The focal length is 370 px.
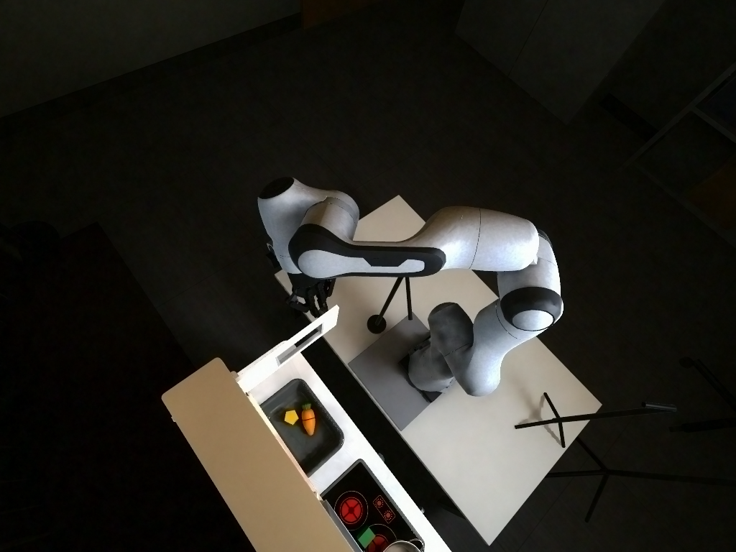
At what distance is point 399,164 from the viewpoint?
225.1cm

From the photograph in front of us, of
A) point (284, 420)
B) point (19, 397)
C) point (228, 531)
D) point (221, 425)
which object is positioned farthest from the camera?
point (19, 397)

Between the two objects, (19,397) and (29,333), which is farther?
(29,333)

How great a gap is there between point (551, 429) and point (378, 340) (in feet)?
2.196

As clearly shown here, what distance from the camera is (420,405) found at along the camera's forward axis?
4.123 feet

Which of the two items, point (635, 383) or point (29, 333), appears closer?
point (29, 333)

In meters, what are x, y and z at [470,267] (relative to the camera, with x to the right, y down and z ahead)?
(0.180, -0.015, 0.657)

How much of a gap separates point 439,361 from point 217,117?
198.7 cm

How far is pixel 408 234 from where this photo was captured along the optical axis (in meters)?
1.539

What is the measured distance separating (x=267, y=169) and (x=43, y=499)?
1714mm

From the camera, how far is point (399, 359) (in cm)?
131.3

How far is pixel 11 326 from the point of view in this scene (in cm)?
159.0

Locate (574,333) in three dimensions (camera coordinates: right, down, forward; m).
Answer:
(1.072, 0.296, 1.936)

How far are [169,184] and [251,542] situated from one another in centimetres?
186.1

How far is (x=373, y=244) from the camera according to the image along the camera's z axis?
0.602m

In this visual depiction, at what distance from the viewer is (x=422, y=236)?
61.2 centimetres

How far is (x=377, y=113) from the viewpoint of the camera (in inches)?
94.48
